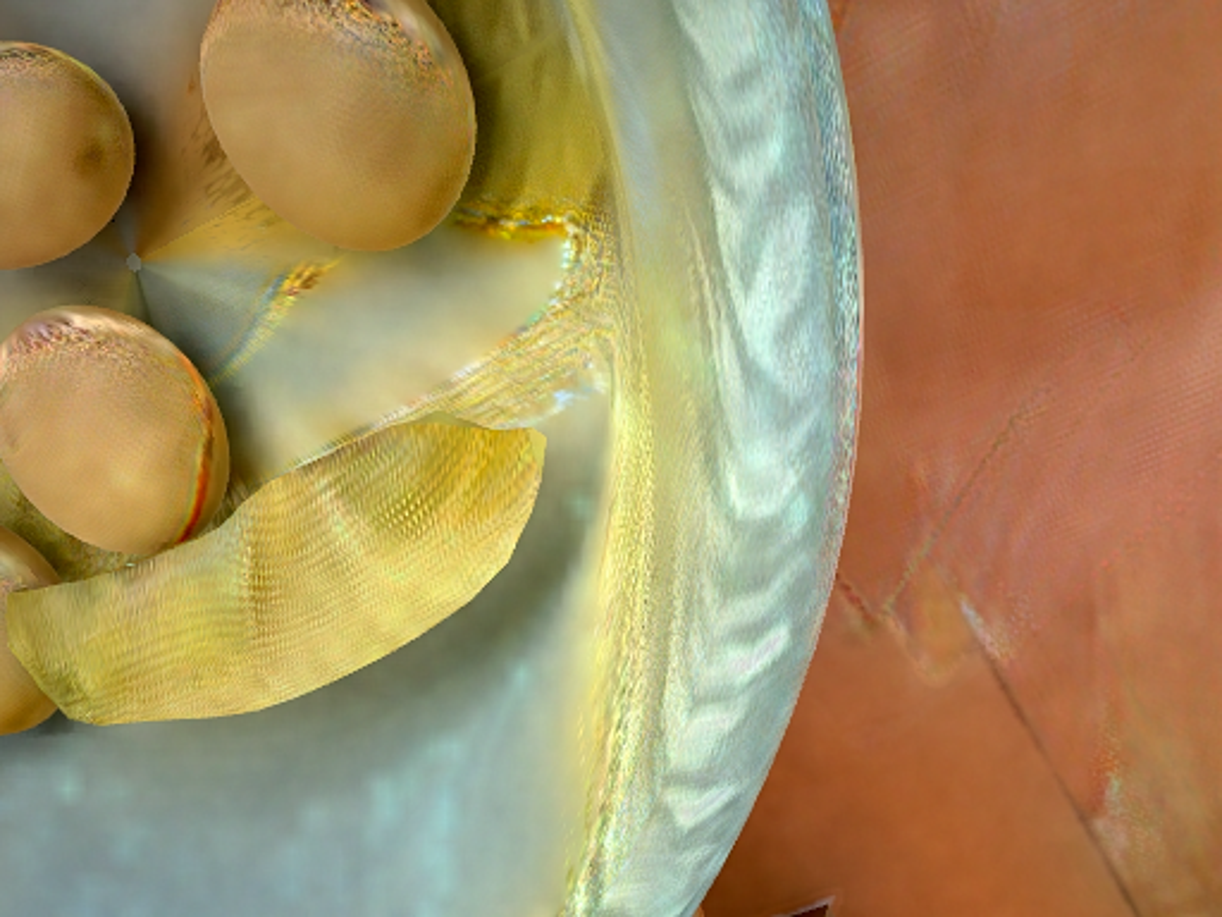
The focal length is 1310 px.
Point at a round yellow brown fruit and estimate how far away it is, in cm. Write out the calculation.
Pixel: (151, 447)
Edges: (114, 311), (114, 551)
Apparent span = 551 - 311 = 240 px
Physical span: about 5.2 cm
Distance = focal length * physical span / apparent span = 1310 * 5.2 / 240 = 28.4 cm
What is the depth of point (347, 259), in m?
0.28
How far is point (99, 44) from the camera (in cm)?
29.0
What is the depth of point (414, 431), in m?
0.24
